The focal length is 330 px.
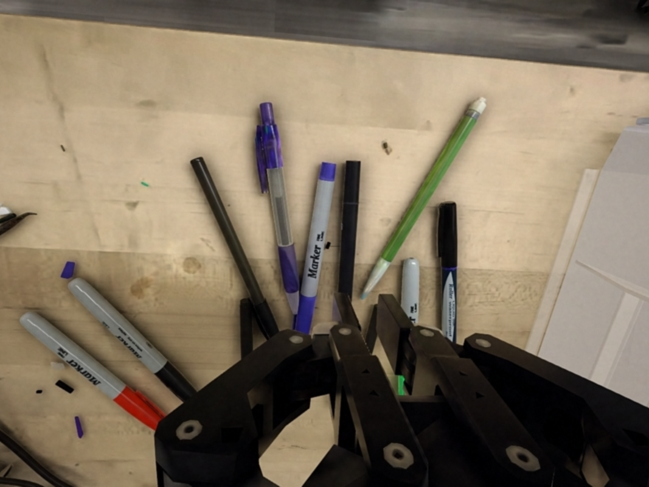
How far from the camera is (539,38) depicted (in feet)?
3.553

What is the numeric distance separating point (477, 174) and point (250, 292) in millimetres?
173

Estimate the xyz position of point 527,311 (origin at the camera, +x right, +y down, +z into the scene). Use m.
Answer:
(0.154, 0.052, 0.263)

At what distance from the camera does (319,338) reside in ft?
0.421

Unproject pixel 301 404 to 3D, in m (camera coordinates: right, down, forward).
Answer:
(-0.008, 0.057, 0.117)

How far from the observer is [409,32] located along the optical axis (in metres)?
1.038

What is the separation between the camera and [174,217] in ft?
0.704

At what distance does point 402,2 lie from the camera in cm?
101.2

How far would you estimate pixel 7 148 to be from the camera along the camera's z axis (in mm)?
192

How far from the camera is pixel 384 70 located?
0.202m

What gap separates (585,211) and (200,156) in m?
0.266

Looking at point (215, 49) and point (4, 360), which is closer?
point (215, 49)

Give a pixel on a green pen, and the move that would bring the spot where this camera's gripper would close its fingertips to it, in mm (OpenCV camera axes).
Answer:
(469, 119), offset (70, -111, 37)

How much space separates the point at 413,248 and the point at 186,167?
0.163 m

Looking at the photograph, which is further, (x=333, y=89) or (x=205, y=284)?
(x=205, y=284)

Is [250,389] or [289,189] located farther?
[289,189]

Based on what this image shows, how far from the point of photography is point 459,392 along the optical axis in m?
0.088

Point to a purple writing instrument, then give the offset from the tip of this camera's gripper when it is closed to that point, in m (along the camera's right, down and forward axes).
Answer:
(270, 152), offset (-0.051, -0.090, 0.028)

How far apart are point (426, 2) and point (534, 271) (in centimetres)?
108.4

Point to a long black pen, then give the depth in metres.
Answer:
(348, 207), 0.214 metres

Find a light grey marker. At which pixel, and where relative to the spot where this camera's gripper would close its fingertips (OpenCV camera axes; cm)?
(86, 294), offset (-17.9, 0.0, 4.2)
